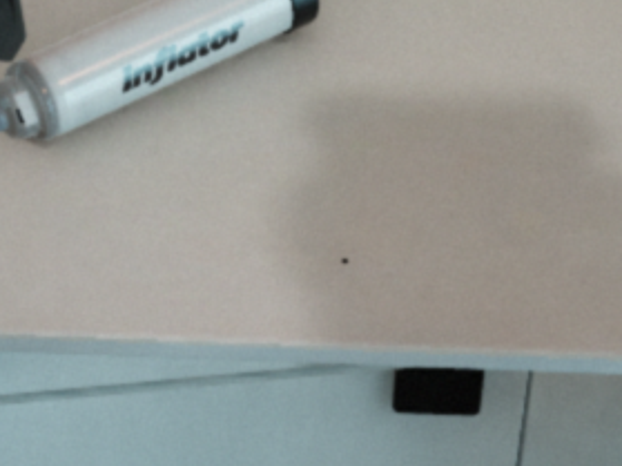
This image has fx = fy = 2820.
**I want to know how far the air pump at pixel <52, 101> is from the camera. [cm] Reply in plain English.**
Maybe 111.3 cm.

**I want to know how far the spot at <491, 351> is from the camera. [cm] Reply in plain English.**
Maybe 106.8 cm.

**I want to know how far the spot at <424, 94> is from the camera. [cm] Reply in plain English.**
Maybe 116.3 cm.

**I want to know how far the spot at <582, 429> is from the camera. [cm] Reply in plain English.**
Maybe 173.6 cm.

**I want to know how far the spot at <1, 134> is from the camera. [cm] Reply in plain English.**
Maybe 113.8 cm.

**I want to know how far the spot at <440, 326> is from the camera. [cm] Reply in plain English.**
Maybe 107.4 cm.

